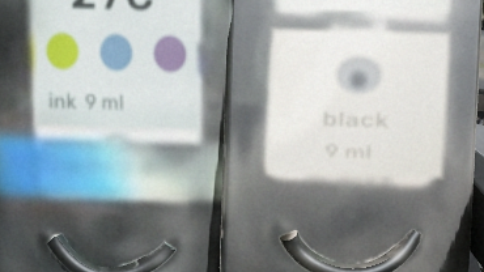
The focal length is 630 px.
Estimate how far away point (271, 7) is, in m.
0.081
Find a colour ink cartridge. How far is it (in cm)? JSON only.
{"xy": [110, 165], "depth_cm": 8.6}
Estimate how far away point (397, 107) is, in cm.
8.2
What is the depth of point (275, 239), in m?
0.083
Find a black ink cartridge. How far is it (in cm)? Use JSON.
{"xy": [348, 29], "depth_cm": 8.2}
